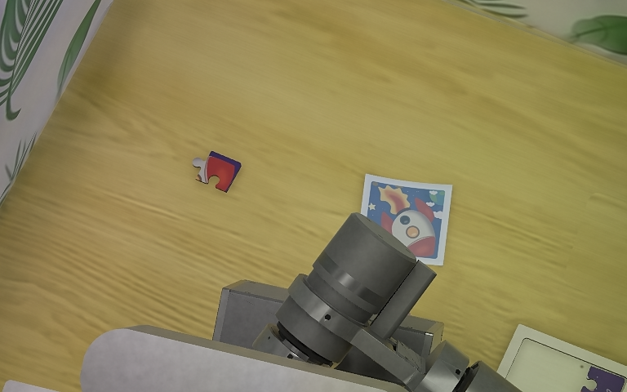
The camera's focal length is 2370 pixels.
**From the viewpoint of this shot, is the spot at <569, 76> under 1 metre away? Format: JSON**
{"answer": false}

**From the viewpoint of this shot, is the spot at <61, 201> under 3 metres away? Format: JSON**
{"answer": true}

**From the viewpoint of this shot, is the spot at <480, 218> under 0.9 metres away? Format: JSON**
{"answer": false}

**From the viewpoint of this shot, is the spot at <96, 231> under 4.3 metres away? Format: JSON**
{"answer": true}

**From the viewpoint of this shot, is the spot at <491, 196> under 1 metre away? Format: JSON**
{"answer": false}

**From the viewpoint of this shot, is the spot at <48, 321> under 1.6 metres away? Format: JSON**
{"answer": false}

**From this vantage point, how far off is the spot at <197, 172> (meters)? Format: JSON**
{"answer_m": 2.05}

**Measure the straight-line distance from the spot at <491, 196> to the spot at <197, 172>. [meters] Format: JSON**
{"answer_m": 0.25}

